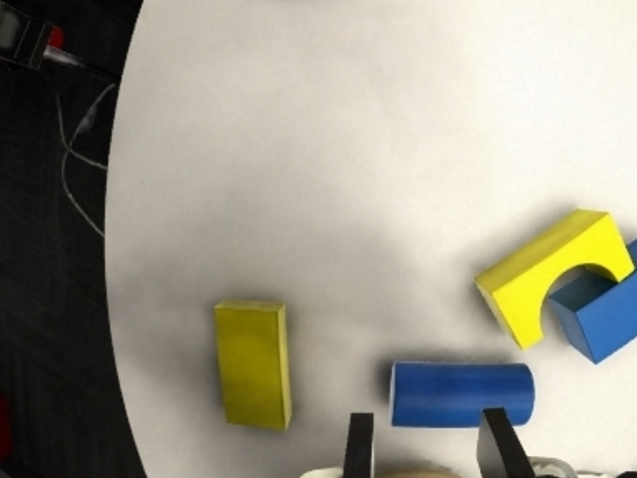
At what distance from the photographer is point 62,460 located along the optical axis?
43.80 inches

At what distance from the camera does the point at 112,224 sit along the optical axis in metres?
0.202

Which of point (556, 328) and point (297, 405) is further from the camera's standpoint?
point (297, 405)

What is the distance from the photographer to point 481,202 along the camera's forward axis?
176 millimetres

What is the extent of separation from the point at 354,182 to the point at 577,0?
5.74 inches

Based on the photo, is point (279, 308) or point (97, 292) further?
point (97, 292)

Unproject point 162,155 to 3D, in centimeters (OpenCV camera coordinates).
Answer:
(-7.7, -3.8, 19.4)

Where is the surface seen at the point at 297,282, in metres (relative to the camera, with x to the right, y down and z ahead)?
(-0.010, 0.020, 0.192)

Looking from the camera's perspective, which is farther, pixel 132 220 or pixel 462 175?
pixel 132 220

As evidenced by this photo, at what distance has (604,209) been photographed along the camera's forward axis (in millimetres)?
168

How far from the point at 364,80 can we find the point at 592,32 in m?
0.119

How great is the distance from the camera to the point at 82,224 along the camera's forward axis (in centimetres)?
97.8

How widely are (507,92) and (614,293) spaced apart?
0.102m

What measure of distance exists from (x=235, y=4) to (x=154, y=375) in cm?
19.4

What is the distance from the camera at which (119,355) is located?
0.212m

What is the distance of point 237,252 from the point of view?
19.4 centimetres

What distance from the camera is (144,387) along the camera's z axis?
212mm

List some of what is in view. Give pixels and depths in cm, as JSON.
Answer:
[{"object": "yellow block", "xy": [240, 345], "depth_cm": 18.4}, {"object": "blue long block", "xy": [626, 310], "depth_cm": 14.4}]
